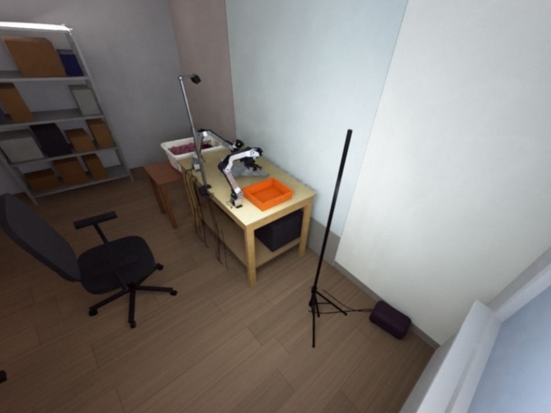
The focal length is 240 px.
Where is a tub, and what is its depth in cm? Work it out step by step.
Pixel: (267, 194)
Opposite edges: (248, 201), (288, 186)
Size in the image = sqrt((288 - 248)^2 + (201 - 186)^2) = 43 px
Physical size ≈ 36.2 cm
Depth = focal length * physical size / size in the image = 240 * 36.2 / 43 = 202.0 cm
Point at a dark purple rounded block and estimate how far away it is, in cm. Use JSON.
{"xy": [390, 323], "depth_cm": 209.9}
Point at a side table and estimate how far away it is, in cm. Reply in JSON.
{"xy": [157, 173], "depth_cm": 254.7}
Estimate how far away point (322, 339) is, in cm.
208.1
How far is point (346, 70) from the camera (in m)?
1.690
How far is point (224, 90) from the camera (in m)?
2.882
